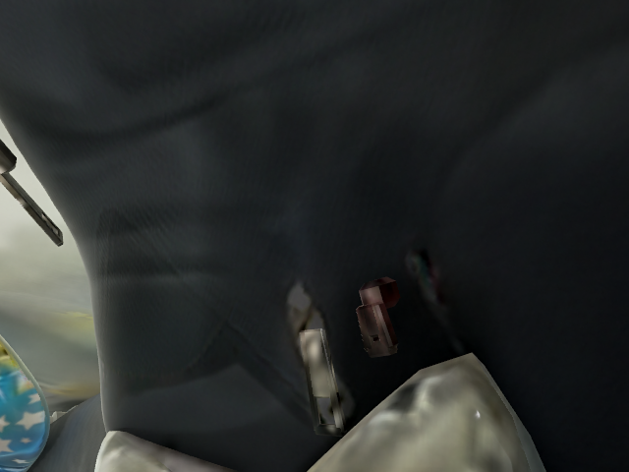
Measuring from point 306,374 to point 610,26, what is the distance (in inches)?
3.85

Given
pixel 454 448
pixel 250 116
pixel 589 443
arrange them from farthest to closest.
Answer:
1. pixel 250 116
2. pixel 589 443
3. pixel 454 448

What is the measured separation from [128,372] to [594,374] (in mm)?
126

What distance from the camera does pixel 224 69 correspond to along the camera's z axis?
0.139 metres

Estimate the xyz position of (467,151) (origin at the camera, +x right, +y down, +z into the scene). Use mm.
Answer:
(24, -13, 102)

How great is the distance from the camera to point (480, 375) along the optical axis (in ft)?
0.262

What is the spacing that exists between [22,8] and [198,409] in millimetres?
107

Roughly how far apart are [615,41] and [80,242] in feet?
0.518

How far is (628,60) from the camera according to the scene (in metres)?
0.079

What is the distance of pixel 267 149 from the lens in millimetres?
141

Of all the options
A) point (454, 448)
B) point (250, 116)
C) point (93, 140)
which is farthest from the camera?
point (93, 140)

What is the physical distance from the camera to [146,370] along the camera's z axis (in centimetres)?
17.4

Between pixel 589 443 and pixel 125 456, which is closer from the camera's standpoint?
pixel 589 443

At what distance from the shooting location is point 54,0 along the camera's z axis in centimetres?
14.9

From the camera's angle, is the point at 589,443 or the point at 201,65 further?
the point at 201,65

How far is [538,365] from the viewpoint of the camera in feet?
0.332

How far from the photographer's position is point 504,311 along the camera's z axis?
0.102m

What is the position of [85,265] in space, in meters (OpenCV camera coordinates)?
(-0.070, 0.009, 0.198)

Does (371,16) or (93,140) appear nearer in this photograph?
(371,16)

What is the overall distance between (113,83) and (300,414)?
0.294 feet

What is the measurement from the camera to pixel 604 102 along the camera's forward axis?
8.2 centimetres

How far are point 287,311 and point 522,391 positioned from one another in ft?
0.203

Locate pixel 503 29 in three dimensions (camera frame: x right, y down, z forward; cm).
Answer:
(2.8, -3.1, 9.5)
